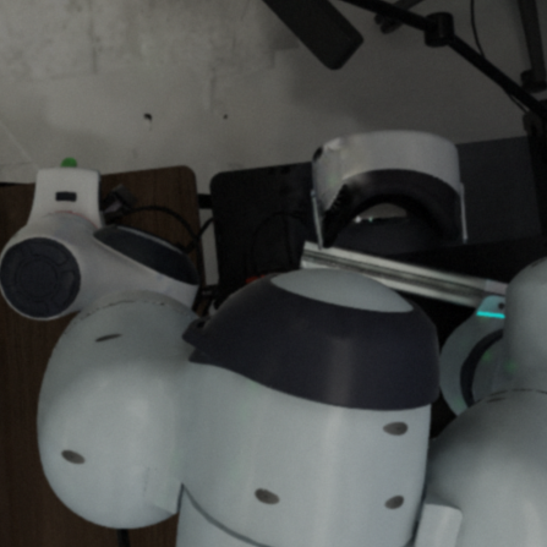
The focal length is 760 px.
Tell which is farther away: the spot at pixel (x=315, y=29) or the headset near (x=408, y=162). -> headset near (x=408, y=162)
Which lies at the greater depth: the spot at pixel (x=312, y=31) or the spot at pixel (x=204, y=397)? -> spot at pixel (x=312, y=31)
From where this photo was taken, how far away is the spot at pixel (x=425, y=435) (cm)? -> 34.5
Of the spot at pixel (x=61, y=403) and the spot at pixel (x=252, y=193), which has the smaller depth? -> spot at pixel (x=61, y=403)
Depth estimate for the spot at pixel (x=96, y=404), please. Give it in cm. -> 37.5
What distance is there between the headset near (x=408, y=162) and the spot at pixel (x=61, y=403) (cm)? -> 56.0
